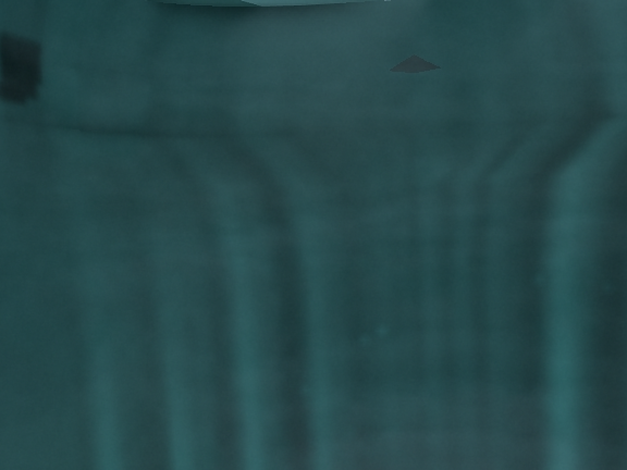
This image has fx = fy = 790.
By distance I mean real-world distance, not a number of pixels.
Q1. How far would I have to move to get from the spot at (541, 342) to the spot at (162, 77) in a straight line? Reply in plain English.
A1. distance from the spot at (541, 342) to the spot at (162, 77) is roughly 44 millimeters

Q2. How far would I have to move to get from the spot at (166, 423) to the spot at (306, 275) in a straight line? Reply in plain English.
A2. distance from the spot at (166, 423) to the spot at (306, 275) is roughly 18 millimeters

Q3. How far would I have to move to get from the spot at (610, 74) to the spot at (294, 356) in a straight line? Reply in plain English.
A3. distance from the spot at (610, 74) to the spot at (294, 356) is roughly 40 millimeters

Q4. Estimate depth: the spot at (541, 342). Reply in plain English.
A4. The distance from the camera to the spot at (541, 342) is 71 millimeters.

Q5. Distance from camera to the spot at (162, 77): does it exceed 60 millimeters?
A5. yes

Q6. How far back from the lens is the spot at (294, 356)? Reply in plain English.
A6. Relative to the camera, the spot at (294, 356) sits at a depth of 73 millimeters.

